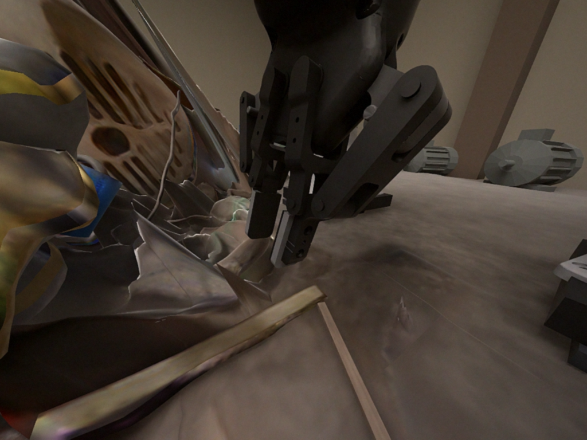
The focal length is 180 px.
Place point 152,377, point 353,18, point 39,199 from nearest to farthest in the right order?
point 39,199 < point 353,18 < point 152,377

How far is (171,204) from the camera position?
33.7 cm

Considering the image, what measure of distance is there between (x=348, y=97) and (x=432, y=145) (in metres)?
1.858

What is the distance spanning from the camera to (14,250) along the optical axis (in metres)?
0.045

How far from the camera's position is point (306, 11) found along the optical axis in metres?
0.077

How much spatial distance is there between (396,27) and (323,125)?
0.042 meters

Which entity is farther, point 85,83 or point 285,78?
point 85,83

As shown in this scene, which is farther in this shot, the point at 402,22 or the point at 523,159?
the point at 523,159

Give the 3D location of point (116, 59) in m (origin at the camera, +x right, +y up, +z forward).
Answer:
(-0.229, 0.208, 0.230)

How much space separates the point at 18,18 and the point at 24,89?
301 mm

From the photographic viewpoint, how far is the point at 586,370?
0.378 ft

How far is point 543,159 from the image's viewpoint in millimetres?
952

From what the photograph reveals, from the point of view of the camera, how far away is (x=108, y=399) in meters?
0.084

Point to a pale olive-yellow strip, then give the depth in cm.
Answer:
[195, 361], 10.2 cm

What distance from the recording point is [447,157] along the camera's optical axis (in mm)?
1426

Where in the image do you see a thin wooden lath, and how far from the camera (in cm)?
[338, 345], 12.0 cm

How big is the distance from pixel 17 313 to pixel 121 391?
5.8cm

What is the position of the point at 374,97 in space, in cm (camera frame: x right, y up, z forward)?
(3.1, 4.7, 6.8)

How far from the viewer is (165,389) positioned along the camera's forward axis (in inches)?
3.60
